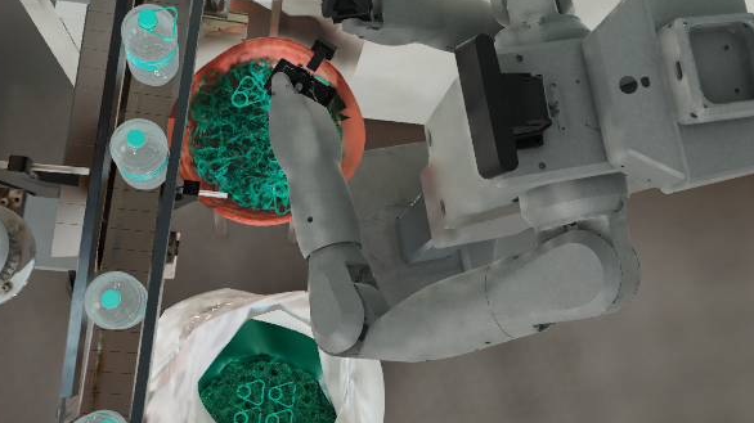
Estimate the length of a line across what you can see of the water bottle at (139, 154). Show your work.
Real size ≈ 9.3 cm
Edge pixels: (117, 166), (167, 141)
Apparent size = sqrt((167 - 117)^2 + (166 - 141)^2) = 56 px
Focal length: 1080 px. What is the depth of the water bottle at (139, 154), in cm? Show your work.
Depth = focal length * real size / apparent size = 1080 * 9.3 / 56 = 179.4 cm
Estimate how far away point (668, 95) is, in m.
1.375
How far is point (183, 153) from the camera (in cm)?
214.7
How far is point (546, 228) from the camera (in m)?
1.496
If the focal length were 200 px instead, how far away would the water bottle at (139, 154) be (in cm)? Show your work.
Depth = focal length * real size / apparent size = 200 * 9.3 / 56 = 33.2 cm
